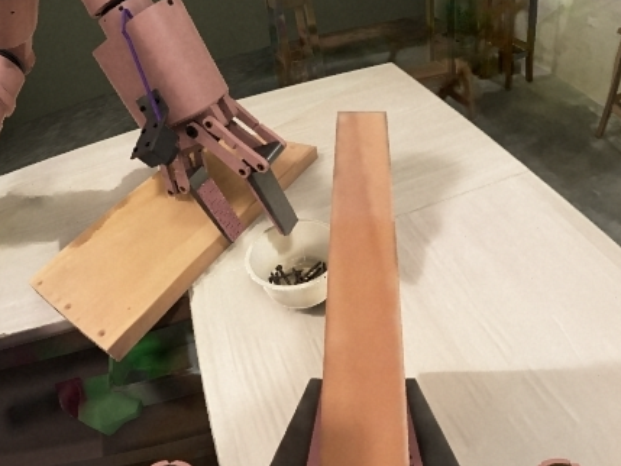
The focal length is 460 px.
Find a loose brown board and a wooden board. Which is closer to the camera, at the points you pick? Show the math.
Loose brown board: pixel (91, 280), depth ≈ 42.4 cm
Wooden board: pixel (374, 304), depth ≈ 11.2 cm
Depths: 11.2 < 42.4
Closer to the camera: wooden board
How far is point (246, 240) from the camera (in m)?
0.490
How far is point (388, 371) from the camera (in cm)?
9.9
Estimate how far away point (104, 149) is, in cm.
71.7
